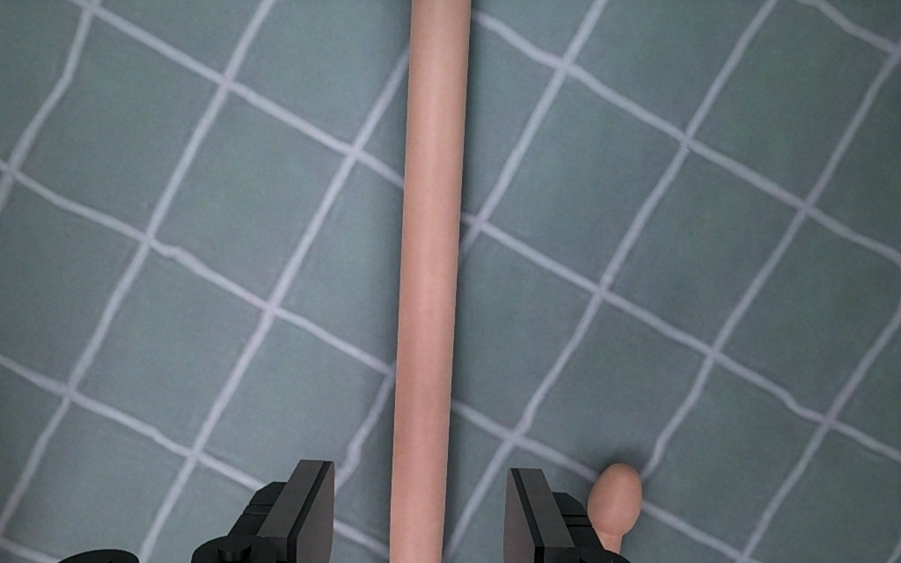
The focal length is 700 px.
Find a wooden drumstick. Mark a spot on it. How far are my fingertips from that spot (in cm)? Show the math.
Where the fingertips would meet: pixel (419, 519), depth ≈ 14.5 cm
Wooden drumstick: pixel (431, 266), depth ≈ 18.0 cm
Forward = object depth − fingertip depth = 18.0 − 14.5 = 3.5 cm
Right of the fingertips ≈ 0.2 cm
Down from the fingertips ≈ -5.3 cm
Distance = √(forward² + right² + down²) = √(3.5² + 0.2² + (-5.3)²) = 6.4 cm
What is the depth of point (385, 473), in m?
0.203
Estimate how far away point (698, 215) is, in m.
0.196
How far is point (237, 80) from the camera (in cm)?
18.9
